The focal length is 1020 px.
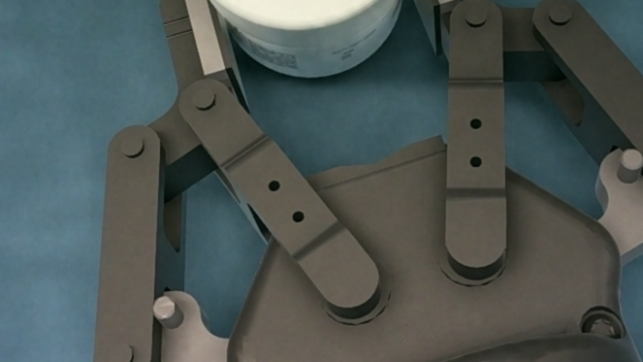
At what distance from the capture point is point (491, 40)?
0.748 feet

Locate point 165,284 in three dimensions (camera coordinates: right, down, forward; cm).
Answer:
(-3.4, 2.2, 22.2)

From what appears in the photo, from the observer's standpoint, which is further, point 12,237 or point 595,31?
point 12,237

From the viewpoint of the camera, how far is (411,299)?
0.21 m

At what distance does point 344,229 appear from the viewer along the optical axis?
0.20 m

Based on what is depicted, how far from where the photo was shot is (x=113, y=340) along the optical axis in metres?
0.21

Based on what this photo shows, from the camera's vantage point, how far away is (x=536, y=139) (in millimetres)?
268

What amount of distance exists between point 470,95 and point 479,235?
3.3cm

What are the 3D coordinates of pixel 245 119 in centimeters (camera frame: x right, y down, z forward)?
(-1.7, -1.4, 22.8)

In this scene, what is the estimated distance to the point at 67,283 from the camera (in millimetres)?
268

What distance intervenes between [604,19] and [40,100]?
0.15 m

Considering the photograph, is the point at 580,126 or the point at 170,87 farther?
the point at 170,87

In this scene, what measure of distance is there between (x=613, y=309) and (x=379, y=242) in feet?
0.16

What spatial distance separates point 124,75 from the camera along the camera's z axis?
27.8 cm

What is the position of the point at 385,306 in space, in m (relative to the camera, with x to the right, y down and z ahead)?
(0.013, 0.025, 0.205)

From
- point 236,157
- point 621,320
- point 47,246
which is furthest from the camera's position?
point 47,246

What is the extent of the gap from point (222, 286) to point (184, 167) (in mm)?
43

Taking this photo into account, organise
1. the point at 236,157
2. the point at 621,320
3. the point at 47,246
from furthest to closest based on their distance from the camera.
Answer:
the point at 47,246 > the point at 236,157 > the point at 621,320

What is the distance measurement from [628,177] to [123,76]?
138 mm

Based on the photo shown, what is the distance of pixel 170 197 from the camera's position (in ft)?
0.79

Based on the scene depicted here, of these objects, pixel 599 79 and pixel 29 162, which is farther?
pixel 29 162

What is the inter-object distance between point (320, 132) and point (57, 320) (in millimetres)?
84

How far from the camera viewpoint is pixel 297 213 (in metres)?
0.21
